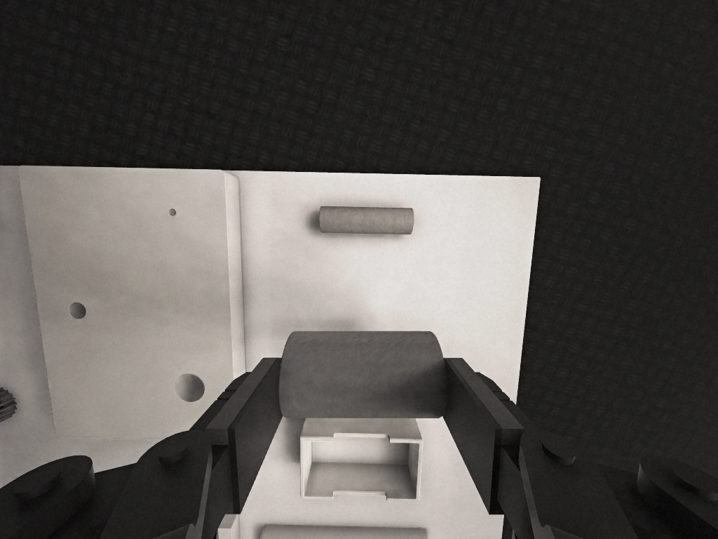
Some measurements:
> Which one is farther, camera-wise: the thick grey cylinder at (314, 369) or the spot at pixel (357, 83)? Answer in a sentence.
That's the spot at pixel (357, 83).
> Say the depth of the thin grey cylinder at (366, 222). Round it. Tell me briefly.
About 13 cm from the camera.
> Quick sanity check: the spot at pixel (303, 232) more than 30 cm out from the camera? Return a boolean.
false
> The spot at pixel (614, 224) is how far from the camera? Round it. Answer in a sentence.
I'd estimate 15 cm.
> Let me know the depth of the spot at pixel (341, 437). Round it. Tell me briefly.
Around 16 cm.
